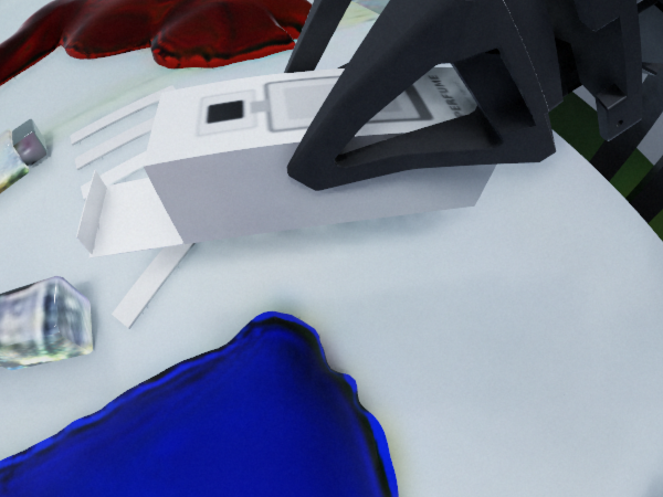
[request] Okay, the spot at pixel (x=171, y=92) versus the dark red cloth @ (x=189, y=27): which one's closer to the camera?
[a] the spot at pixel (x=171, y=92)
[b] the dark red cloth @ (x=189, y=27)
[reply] [a]
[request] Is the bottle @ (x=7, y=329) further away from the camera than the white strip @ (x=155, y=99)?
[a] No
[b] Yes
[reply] [a]
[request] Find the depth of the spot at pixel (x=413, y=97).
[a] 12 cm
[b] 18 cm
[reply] [a]
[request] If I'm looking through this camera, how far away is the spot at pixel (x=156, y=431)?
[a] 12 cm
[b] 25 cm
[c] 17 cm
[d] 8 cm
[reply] [a]
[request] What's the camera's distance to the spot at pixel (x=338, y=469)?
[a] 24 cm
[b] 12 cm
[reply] [b]
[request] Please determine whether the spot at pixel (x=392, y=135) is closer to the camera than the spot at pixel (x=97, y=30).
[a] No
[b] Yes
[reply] [b]
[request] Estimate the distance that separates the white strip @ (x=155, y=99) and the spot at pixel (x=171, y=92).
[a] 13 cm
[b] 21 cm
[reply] [b]
